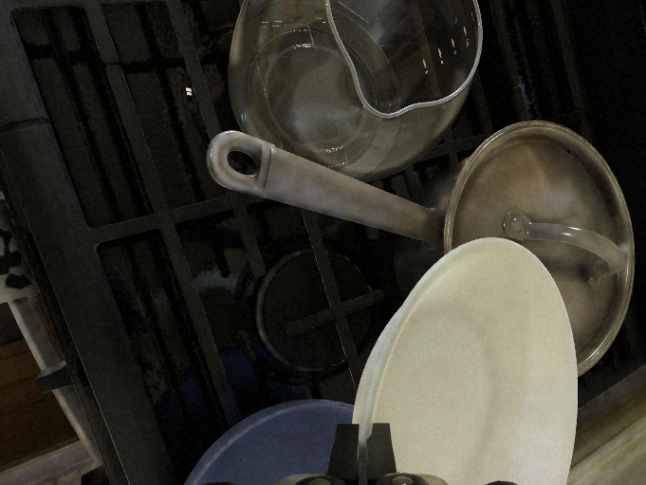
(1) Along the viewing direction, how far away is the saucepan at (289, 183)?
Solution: 25.6 cm.
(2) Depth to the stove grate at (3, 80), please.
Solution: 31.1 cm.
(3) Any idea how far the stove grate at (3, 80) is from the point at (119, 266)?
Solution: 13.1 cm.
